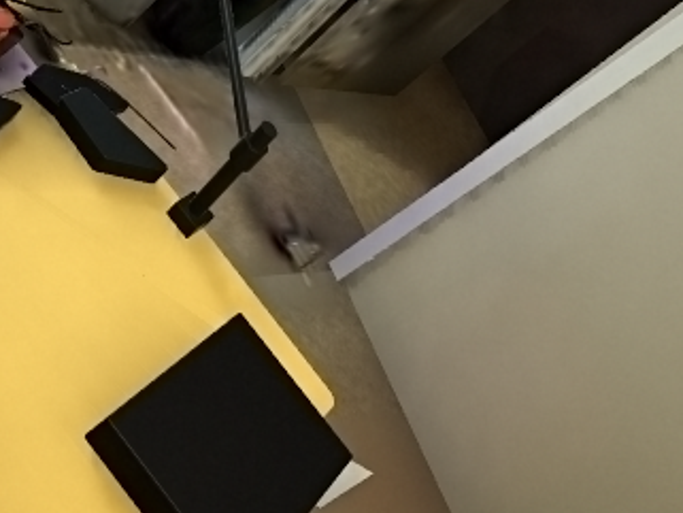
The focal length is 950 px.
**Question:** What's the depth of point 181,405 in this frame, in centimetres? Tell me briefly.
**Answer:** 137 cm, roughly.

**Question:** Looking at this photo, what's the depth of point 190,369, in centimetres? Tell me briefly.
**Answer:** Close to 142 cm.

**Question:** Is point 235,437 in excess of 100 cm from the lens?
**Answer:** yep

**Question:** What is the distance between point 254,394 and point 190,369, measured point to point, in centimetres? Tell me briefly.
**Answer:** 12 cm

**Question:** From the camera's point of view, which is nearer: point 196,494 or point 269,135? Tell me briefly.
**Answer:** Point 196,494 is the nearer one.

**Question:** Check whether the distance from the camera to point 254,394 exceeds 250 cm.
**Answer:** nope

